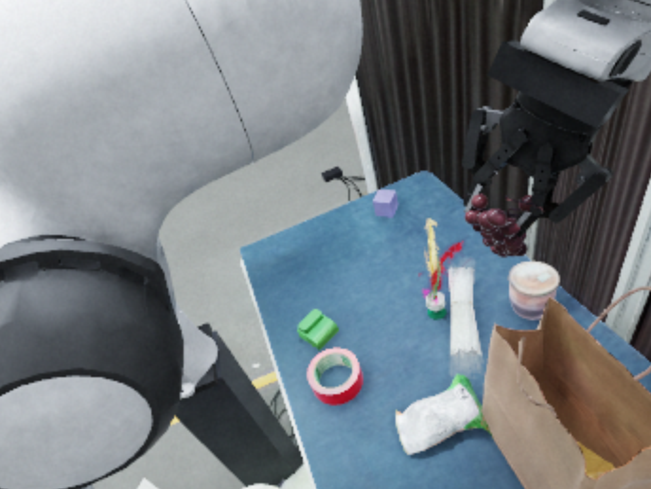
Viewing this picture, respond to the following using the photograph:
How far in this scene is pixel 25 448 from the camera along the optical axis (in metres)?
0.158

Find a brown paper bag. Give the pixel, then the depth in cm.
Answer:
(530,381), 49.9 cm

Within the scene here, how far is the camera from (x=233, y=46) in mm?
173

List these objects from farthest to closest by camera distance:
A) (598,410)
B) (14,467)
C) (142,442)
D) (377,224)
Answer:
(377,224)
(598,410)
(142,442)
(14,467)

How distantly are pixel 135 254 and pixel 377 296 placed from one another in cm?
83.4

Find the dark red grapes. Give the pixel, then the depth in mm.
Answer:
(485, 220), 439 mm

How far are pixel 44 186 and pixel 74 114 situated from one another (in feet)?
0.109

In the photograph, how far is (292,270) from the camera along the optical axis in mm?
1124

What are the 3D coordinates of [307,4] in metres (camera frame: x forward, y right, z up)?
(0.180, -0.007, 0.095)

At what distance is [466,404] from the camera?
2.314ft

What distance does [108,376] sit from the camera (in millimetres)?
168

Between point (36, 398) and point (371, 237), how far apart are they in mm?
1011

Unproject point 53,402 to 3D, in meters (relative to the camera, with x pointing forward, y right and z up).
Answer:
(0.158, -0.100, -0.059)

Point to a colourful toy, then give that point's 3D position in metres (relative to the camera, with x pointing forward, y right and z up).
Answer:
(441, 285), at (0.838, 0.222, -0.081)

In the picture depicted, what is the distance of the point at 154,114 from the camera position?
0.173m

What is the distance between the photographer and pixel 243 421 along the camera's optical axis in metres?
1.048

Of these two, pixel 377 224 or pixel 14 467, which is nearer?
pixel 14 467

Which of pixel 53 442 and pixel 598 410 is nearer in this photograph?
pixel 53 442

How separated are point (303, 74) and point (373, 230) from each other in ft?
3.210

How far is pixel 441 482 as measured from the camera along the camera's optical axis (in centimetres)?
67.3
